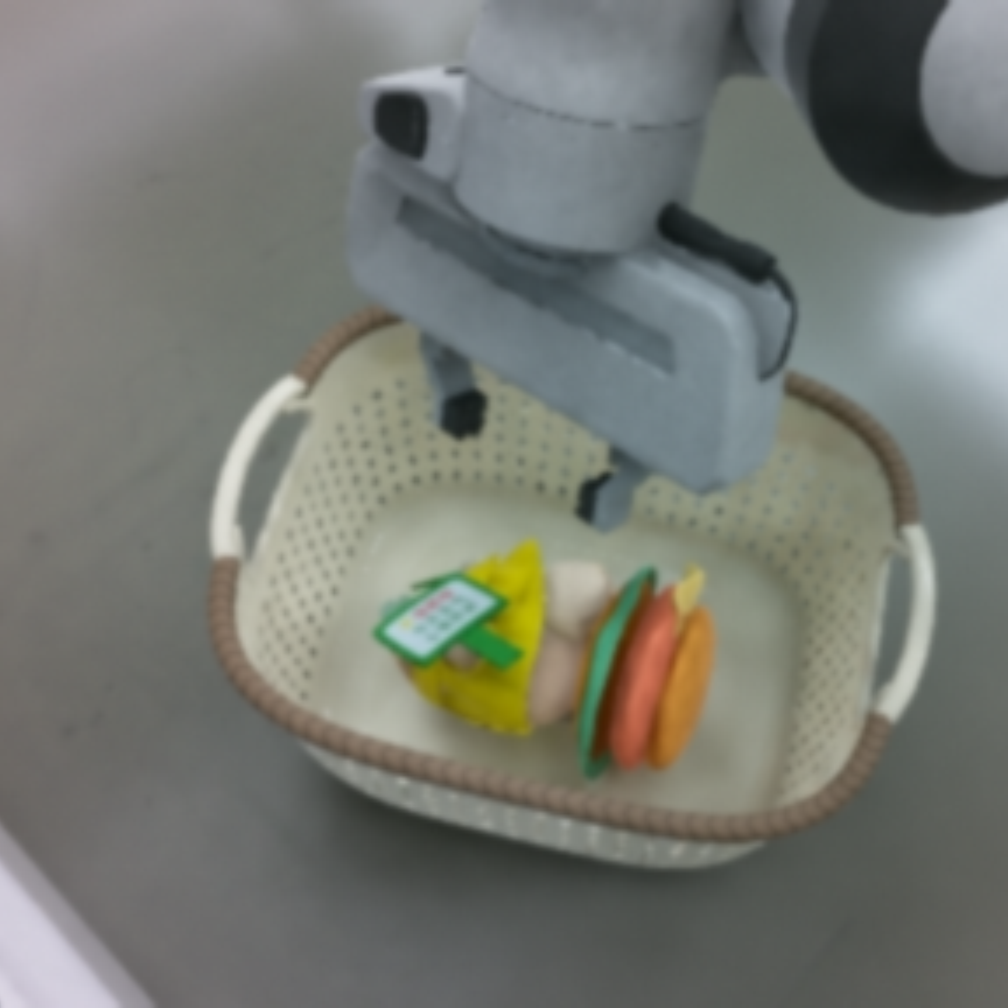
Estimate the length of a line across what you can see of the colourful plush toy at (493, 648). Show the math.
Actual span ~ 15.0 cm
Opposite edges: (371, 630), (710, 682)
Span in the image = sqrt((710 - 371)**2 + (682 - 630)**2) = 343 px
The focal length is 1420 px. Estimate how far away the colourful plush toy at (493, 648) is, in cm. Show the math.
Distance from the camera = focal length * actual span / span in the image = 1420 * 15.0 / 343 = 62.1 cm
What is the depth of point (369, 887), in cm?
69.1
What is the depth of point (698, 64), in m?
0.477
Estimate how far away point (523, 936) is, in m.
0.685
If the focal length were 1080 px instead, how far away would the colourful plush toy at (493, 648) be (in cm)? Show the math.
Distance from the camera = focal length * actual span / span in the image = 1080 * 15.0 / 343 = 47.2 cm
